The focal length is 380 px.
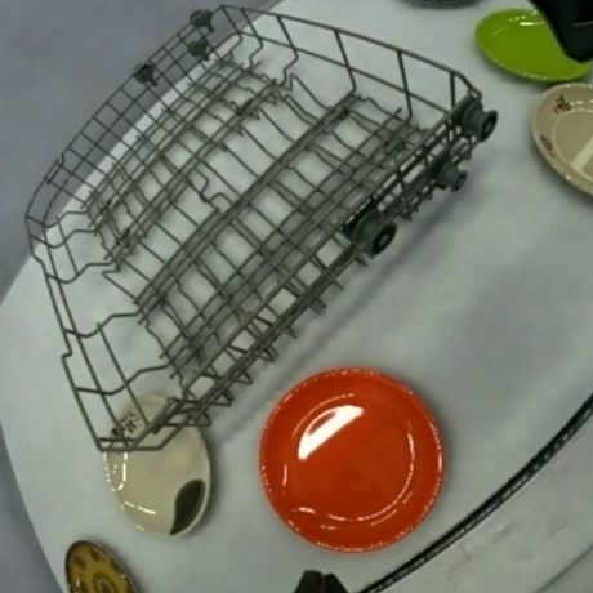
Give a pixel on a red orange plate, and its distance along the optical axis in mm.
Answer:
[344,471], 283 mm

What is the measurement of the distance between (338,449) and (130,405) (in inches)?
8.94

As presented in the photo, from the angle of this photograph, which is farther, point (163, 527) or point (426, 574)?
point (163, 527)

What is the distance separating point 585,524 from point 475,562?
96mm

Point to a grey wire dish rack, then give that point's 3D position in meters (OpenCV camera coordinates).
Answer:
[373,233], at (0.049, -0.040, 0.236)

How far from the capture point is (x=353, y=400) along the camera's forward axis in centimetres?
29.7

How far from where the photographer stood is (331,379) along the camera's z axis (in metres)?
0.298

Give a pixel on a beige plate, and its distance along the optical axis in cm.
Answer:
[591, 152], 26.9 cm

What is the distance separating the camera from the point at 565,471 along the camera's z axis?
0.217m

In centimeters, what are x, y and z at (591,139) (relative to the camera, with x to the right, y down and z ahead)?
(29.2, -15.9, 27.2)

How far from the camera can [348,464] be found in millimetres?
283

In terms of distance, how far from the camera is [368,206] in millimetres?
250

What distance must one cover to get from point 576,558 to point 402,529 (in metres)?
0.155

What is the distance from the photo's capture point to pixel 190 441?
34.3 centimetres

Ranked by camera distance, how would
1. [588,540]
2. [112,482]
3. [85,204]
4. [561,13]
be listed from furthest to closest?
1. [85,204]
2. [112,482]
3. [588,540]
4. [561,13]

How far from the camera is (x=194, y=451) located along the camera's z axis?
338 millimetres

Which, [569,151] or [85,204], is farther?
[85,204]

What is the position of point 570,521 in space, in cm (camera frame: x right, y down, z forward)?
(21.3, 17.6, 20.2)

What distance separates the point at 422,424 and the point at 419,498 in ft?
0.192

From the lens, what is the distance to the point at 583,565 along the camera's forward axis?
0.596 ft
